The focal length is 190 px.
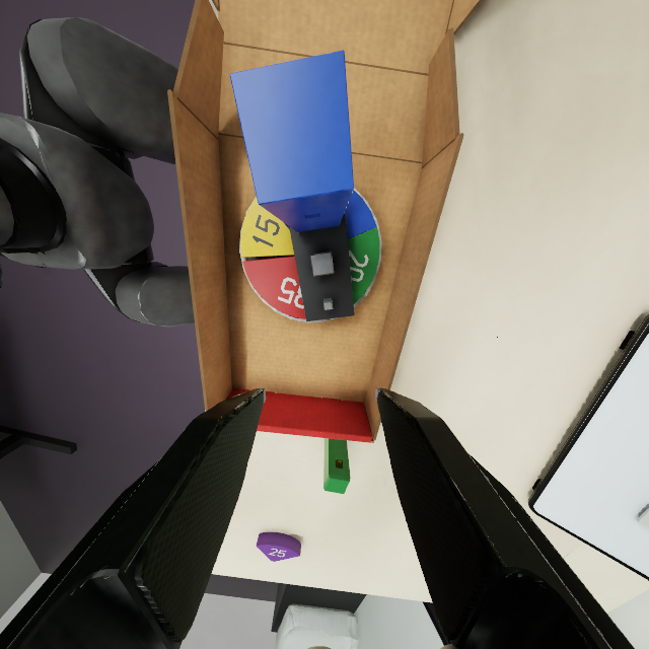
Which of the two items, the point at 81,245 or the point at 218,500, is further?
the point at 81,245

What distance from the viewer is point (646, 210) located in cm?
15.6

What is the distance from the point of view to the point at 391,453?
0.201ft

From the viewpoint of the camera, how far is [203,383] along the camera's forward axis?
0.536ft

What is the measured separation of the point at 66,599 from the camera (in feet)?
0.076

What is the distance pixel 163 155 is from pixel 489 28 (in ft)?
1.109

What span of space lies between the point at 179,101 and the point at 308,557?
1.946 ft

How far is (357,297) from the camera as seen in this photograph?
161mm

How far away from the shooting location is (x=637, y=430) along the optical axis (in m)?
0.194

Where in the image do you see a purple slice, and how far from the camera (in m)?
(276, 545), 0.305 m

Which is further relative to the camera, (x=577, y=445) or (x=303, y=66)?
(x=577, y=445)

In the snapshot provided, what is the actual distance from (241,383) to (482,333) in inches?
10.16

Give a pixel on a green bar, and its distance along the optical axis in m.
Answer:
[339,481], 0.186 m

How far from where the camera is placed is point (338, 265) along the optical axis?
144 millimetres

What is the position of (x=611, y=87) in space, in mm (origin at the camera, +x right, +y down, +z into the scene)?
(195, -161, 131)

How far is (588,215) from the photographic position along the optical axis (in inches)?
6.20

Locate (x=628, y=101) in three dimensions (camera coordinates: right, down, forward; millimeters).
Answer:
(210, -154, 134)

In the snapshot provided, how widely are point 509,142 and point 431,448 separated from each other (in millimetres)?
221

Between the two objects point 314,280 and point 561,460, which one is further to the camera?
point 561,460
